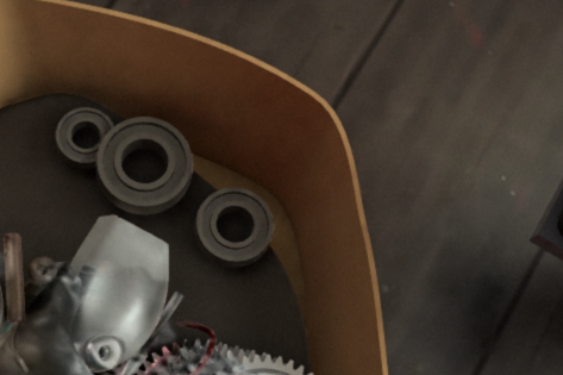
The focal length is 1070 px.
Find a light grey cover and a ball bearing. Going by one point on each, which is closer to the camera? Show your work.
Light grey cover: at (122, 255), depth ≈ 54.6 cm
Ball bearing: at (174, 152), depth ≈ 61.1 cm
Depths: 54.6 < 61.1
Answer: light grey cover
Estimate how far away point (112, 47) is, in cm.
58.9
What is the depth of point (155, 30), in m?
0.56
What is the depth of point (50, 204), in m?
0.62
